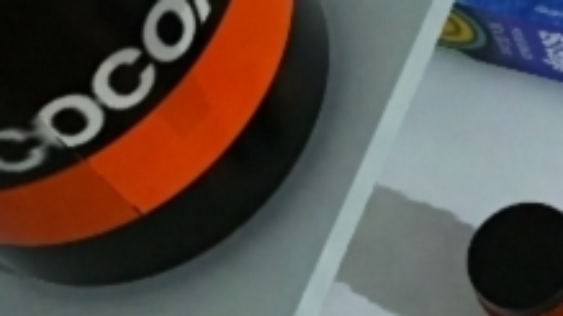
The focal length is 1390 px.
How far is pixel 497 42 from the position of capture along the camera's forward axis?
3.089ft

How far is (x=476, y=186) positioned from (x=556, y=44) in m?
0.110

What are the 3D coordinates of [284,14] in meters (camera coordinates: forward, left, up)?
(0.575, -0.001, 0.059)

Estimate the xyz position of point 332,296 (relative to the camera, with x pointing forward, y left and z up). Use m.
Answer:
(0.939, -0.035, -0.094)

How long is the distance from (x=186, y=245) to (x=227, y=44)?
0.096 metres

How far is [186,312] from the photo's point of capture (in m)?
0.598

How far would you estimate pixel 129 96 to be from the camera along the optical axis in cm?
51.3

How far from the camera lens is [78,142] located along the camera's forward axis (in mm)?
517

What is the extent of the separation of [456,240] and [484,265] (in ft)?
0.511

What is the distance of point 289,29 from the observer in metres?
0.579

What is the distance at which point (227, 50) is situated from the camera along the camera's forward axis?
540 mm

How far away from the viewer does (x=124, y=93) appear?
1.677 ft

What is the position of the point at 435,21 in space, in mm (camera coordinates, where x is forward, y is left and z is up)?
(631, -70, 62)

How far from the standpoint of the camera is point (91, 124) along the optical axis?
1.683ft

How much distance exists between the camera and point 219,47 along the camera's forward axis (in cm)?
53.5
